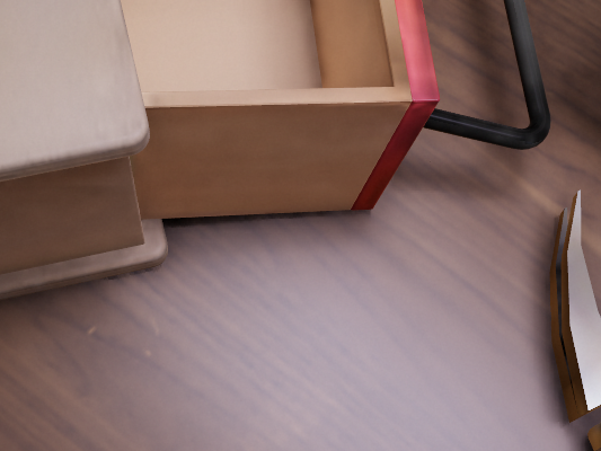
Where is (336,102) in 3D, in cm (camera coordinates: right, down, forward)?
(1.1, -3.8, 33.1)

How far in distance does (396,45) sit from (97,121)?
0.099 metres

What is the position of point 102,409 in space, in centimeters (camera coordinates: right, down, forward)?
(-7.1, 6.6, 38.6)

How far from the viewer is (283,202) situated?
40.1cm

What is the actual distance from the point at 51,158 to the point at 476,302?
18.2 cm

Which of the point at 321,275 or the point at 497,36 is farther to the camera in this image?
the point at 497,36

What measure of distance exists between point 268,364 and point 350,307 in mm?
38

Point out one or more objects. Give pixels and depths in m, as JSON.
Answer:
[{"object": "hammer", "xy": [600, 364], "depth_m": 0.380}]

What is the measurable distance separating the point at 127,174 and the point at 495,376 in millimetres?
158

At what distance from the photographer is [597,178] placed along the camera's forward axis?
43.2cm

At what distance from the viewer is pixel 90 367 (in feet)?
1.282

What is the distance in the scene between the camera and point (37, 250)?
377 millimetres

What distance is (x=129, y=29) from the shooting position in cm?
42.4

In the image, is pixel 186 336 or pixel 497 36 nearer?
pixel 186 336

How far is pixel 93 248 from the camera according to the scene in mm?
389

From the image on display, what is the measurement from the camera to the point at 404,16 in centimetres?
34.7

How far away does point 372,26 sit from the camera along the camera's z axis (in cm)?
35.7

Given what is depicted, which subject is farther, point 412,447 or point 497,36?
point 497,36
